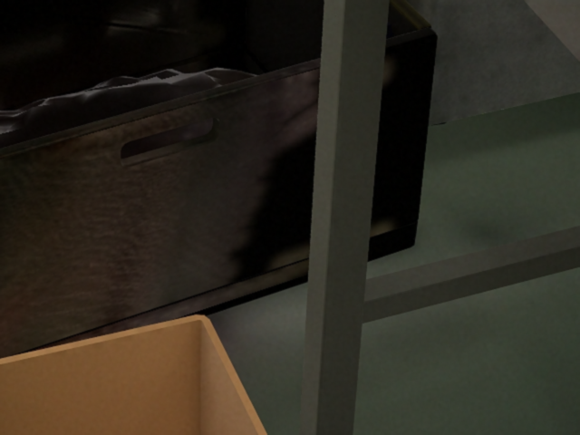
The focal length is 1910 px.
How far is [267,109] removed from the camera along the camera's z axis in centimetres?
184.9

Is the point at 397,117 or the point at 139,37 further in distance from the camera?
the point at 139,37

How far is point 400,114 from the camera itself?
194.5cm

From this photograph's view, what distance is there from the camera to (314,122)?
6.207 ft

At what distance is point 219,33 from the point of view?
2279 mm

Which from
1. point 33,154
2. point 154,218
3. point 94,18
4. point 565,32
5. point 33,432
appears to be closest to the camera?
point 565,32

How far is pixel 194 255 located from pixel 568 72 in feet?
1.741

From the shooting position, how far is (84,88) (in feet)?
7.312

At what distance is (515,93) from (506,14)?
115mm

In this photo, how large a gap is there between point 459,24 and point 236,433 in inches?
38.81

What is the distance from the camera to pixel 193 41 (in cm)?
226.6

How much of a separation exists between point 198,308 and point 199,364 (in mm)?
746

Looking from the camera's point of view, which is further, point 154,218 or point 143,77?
point 143,77

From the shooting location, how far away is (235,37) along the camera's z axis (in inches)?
90.36

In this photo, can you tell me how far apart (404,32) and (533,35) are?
0.794 feet

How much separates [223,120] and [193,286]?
0.203 metres

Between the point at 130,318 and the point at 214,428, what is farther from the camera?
the point at 130,318

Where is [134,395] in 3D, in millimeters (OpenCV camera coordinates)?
(-99, 114, 1219)

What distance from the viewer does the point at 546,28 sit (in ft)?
6.968

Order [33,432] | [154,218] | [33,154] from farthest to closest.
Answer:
[154,218]
[33,154]
[33,432]

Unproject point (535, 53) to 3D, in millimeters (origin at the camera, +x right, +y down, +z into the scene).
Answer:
(275, -184, 2141)

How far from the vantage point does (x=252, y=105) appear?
1.836 m

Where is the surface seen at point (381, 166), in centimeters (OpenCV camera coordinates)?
(9.5, -5.3, 197.7)
